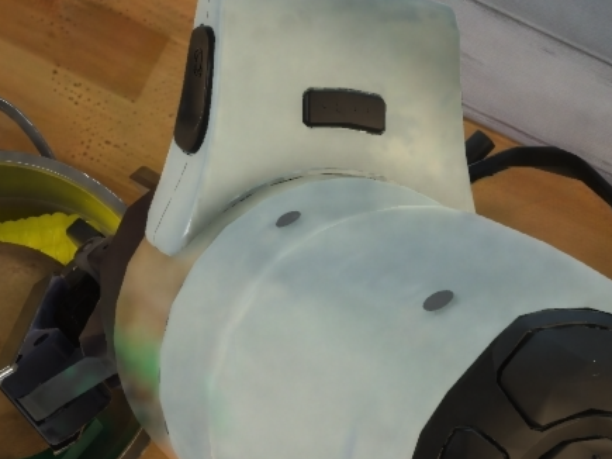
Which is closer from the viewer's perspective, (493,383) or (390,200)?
(493,383)

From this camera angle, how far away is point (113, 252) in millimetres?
524

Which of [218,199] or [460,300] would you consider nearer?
[460,300]

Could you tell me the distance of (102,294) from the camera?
0.530 metres

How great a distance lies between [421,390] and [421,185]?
0.139m

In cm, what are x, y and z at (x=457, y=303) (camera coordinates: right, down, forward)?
(2.7, 1.3, 34.1)

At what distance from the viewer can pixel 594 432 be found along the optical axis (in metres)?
0.331

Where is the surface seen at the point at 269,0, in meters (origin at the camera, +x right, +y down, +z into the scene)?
(-0.009, -0.054, 0.456)

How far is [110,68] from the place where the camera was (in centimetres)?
74.7

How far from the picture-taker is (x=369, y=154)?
45.9 cm

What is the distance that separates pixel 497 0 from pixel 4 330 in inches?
7.57

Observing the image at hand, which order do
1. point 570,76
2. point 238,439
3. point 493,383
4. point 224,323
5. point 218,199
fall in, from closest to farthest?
point 493,383 < point 238,439 < point 224,323 < point 218,199 < point 570,76

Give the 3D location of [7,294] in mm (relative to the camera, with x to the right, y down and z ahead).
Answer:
(-98, 21, 635)

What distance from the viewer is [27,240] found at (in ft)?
2.285

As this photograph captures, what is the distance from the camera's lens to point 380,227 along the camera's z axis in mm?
386

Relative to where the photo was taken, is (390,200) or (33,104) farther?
(33,104)

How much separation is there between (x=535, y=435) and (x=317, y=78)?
6.02 inches

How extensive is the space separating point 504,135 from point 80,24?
170 millimetres

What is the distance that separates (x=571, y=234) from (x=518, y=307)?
0.400 m

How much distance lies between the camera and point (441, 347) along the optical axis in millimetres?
334

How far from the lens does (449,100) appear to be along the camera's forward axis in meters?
0.469

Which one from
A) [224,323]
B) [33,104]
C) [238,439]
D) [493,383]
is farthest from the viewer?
[33,104]

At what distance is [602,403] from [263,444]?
0.227 ft
